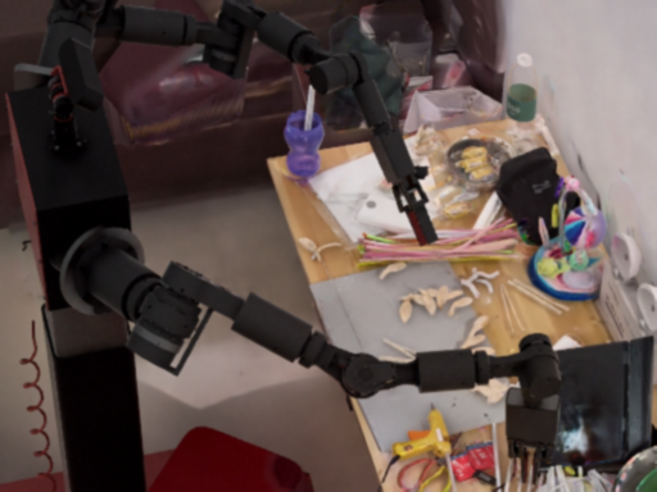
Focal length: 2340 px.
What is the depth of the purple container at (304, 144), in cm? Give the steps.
Physical size: about 14.4 cm
Opposite edges: (304, 110), (304, 176)
Size in pixels = 176 - 110 = 66 px
Distance from the camera = focal length * physical size / size in pixels = 2340 * 14.4 / 66 = 510.5 cm
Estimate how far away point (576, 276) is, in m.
4.682
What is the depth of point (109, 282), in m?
4.010
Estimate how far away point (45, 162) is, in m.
4.151
